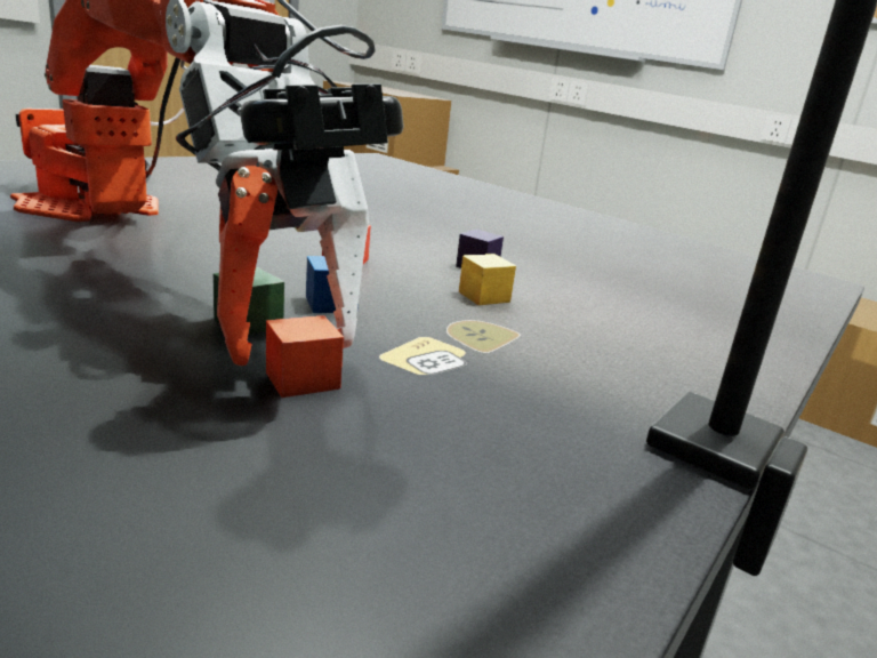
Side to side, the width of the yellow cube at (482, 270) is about 1.6 inches.
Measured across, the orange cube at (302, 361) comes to 1.6 inches.
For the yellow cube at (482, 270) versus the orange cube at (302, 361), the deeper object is the yellow cube.
